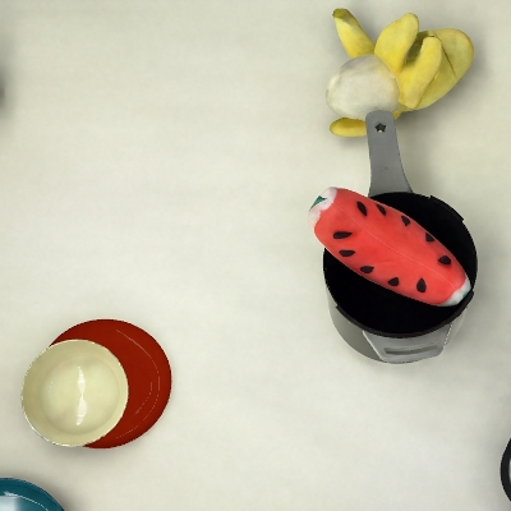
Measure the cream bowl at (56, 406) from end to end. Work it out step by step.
Real size ≈ 8.0 cm
Edge pixels: (75, 339), (75, 446)
Size in pixels = 446 − 339 = 107 px
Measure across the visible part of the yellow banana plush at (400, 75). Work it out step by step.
Real size ≈ 10.0 cm
Edge pixels: (334, 71), (458, 80)
Size in pixels = √((458 − 334)² + (80 − 71)²) = 124 px
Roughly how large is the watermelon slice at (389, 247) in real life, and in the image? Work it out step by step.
Real size ≈ 13.2 cm
Edge pixels: (310, 208), (470, 288)
Size in pixels = √((470 − 310)² + (288 − 208)²) = 179 px
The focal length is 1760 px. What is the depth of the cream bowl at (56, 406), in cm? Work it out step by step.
Depth = focal length × real size / size in pixels = 1760 × 8.0 / 107 = 131.6 cm
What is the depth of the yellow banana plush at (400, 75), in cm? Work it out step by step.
Depth = focal length × real size / size in pixels = 1760 × 10.0 / 124 = 141.9 cm
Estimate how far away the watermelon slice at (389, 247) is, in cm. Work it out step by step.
Depth = focal length × real size / size in pixels = 1760 × 13.2 / 179 = 129.8 cm
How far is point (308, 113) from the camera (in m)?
1.397
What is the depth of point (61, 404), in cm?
133.4
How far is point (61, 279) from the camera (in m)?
1.362
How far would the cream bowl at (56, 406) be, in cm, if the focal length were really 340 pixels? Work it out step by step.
Depth = focal length × real size / size in pixels = 340 × 8.0 / 107 = 25.4 cm
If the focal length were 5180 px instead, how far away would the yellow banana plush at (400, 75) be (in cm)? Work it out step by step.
Depth = focal length × real size / size in pixels = 5180 × 10.0 / 124 = 417.7 cm
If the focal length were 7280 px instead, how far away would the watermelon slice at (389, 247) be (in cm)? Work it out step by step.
Depth = focal length × real size / size in pixels = 7280 × 13.2 / 179 = 536.8 cm
